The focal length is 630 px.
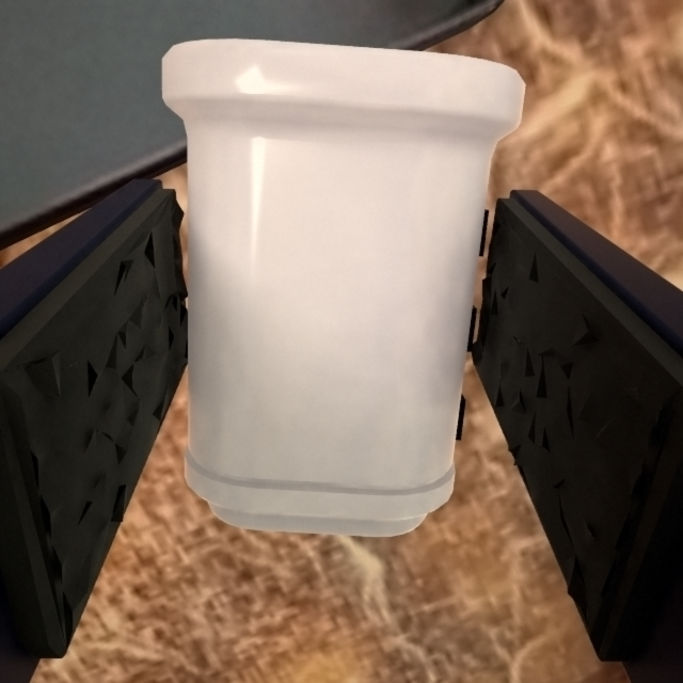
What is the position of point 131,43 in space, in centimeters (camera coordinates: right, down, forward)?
(-4.3, -6.2, 13.0)

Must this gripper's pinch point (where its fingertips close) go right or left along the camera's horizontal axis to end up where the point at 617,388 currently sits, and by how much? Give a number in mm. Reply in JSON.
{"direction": "right", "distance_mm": 22}

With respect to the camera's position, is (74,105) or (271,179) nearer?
(271,179)

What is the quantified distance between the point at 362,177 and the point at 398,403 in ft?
0.088

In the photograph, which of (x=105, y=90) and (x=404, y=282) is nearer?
(x=404, y=282)

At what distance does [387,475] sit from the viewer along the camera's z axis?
7.9cm

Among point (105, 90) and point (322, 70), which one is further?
point (105, 90)

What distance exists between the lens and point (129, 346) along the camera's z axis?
6.3 cm

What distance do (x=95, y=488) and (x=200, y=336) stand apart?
27 millimetres

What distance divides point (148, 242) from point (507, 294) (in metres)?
0.042

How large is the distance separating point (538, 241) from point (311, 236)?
0.081 ft

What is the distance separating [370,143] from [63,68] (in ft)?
0.310

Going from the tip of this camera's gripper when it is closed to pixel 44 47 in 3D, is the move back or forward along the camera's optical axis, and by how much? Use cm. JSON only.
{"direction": "forward", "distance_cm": 4.2}

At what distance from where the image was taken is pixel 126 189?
0.077 m

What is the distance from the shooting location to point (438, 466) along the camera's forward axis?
0.267 ft

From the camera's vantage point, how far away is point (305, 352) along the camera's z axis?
0.074 meters

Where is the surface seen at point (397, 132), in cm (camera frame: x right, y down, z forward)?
(0.6, -2.2, 6.8)

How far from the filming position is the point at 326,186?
0.069 metres

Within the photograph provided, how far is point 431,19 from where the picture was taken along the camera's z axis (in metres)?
0.129

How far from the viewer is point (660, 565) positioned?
44mm

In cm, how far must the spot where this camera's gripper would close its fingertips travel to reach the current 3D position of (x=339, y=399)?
2.0

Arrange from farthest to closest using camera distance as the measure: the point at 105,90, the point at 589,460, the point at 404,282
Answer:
the point at 105,90 → the point at 404,282 → the point at 589,460

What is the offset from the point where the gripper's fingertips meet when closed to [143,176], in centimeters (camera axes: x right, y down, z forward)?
(-4.3, -2.8, 4.9)

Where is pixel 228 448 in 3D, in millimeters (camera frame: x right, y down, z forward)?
(-14, 13, 78)

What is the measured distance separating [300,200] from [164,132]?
7.8 centimetres

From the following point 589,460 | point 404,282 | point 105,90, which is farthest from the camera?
point 105,90

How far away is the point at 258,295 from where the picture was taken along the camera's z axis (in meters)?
0.073
